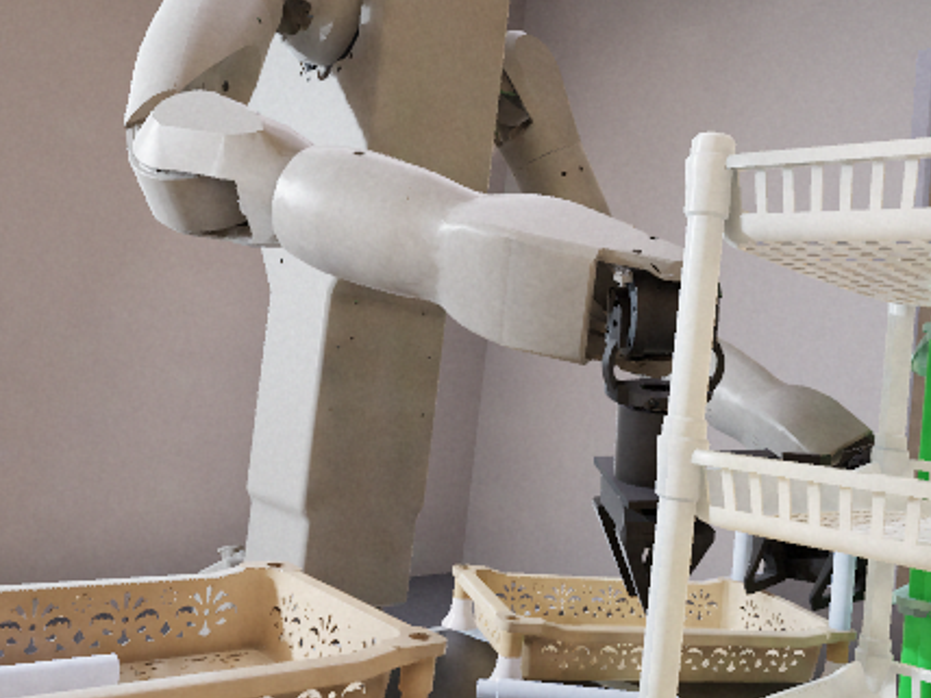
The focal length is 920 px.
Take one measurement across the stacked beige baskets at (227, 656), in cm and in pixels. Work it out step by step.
True span ≈ 25.0 cm
Opposite edges: (4, 656), (441, 656)
Span in the image = 441 − 4 = 437 px
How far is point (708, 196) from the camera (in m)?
0.462
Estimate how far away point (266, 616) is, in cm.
60.7
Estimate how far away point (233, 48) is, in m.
0.902
